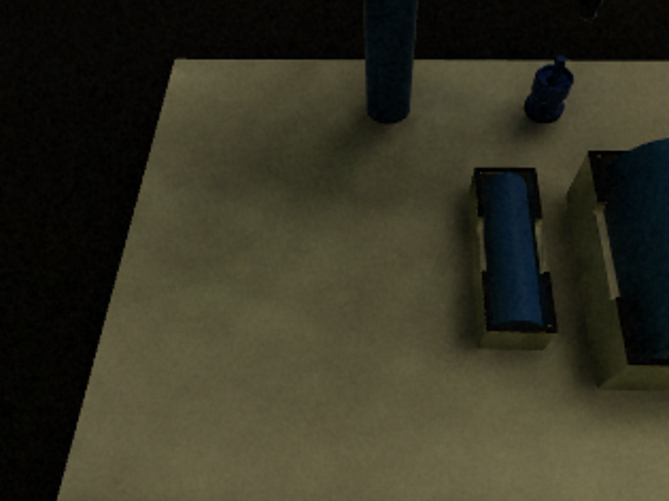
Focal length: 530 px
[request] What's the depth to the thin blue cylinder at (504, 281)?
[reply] 141 millimetres
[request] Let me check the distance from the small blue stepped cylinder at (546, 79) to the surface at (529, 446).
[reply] 121 millimetres
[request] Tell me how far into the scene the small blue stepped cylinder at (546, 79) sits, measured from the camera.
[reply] 180 millimetres
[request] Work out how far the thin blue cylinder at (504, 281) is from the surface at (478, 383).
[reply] 29 millimetres
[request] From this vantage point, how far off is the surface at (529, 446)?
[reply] 129 millimetres
